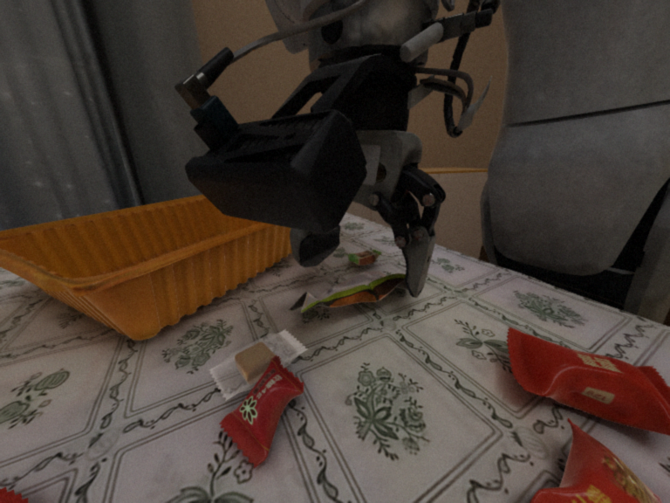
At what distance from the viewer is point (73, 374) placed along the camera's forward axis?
0.155 metres

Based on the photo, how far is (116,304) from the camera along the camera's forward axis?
0.508 ft

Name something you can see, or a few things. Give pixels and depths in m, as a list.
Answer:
- green wrapped brown candy (364, 255): 0.291 m
- red snack pack (646, 390): 0.109 m
- clear wrapped beige candy (243, 368): 0.137 m
- orange plastic tray (166, 249): 0.340 m
- red candy (254, 442): 0.112 m

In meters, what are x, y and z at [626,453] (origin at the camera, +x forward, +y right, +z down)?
(0.108, 0.128, 0.089)

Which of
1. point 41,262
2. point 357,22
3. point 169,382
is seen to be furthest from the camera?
point 41,262

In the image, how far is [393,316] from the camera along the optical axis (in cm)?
20.6

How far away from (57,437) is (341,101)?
20.6 cm

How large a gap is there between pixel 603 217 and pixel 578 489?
1.065ft

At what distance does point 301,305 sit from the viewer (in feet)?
0.661

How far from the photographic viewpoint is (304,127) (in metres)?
0.084

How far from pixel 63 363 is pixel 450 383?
24.7 centimetres

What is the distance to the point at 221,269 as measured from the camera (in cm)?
22.2

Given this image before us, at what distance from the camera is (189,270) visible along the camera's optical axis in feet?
0.627

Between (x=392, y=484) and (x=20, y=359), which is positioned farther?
(x=20, y=359)

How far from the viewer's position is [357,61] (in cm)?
11.1

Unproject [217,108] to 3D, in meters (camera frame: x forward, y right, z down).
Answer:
(0.094, -0.045, -0.054)

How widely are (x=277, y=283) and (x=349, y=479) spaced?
182 mm

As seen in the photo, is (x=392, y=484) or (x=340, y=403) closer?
(x=392, y=484)
